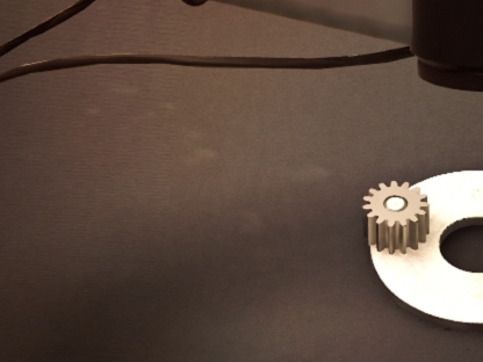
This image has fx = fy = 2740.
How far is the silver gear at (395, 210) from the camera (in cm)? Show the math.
True size: about 4.4 cm
Edge pixels: (395, 181), (395, 249)
Apparent size = 249 - 181 = 68 px
Depth = focal length * true size / apparent size = 2740 * 4.4 / 68 = 177.3 cm
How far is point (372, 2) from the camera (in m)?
1.25
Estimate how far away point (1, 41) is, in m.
1.89
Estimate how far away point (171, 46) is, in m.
1.89
